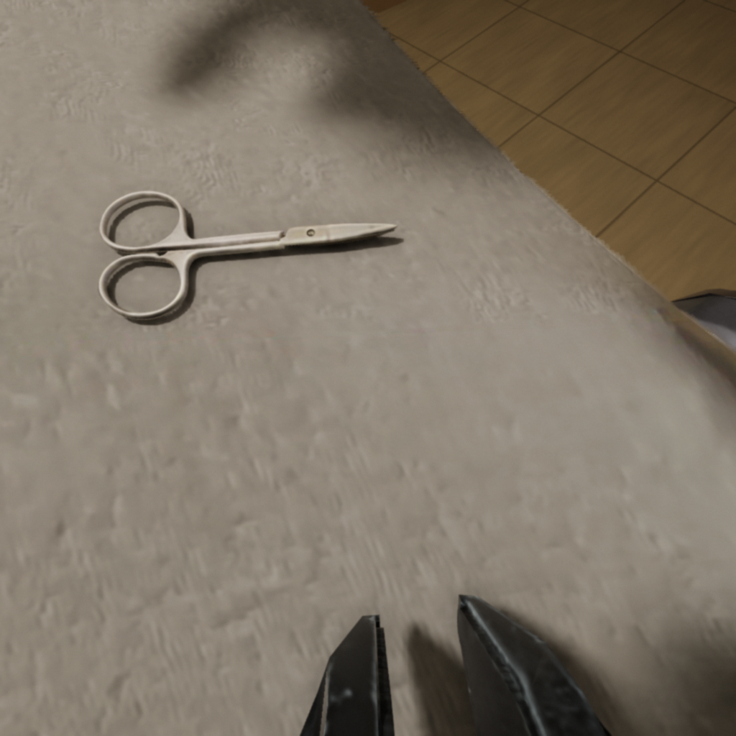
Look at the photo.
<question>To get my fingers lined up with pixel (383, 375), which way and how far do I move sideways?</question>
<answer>Left by 0.6 centimetres.</answer>
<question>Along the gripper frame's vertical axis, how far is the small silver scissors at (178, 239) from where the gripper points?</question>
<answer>Up by 8.1 centimetres.</answer>
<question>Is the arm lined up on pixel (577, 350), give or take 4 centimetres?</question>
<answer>No.</answer>
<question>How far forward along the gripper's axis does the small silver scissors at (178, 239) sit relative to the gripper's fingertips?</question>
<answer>4.1 centimetres.</answer>
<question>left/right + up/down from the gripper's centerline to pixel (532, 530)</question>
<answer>Right by 3.0 centimetres, then up by 0.9 centimetres.</answer>
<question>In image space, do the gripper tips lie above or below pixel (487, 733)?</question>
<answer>Above.</answer>
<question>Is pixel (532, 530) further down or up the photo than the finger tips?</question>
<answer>Up.</answer>
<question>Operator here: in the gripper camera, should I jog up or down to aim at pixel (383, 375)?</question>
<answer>Up.</answer>
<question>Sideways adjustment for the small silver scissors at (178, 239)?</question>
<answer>Left by 6.2 centimetres.</answer>
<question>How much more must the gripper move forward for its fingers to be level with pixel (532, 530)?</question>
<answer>1.7 centimetres.</answer>
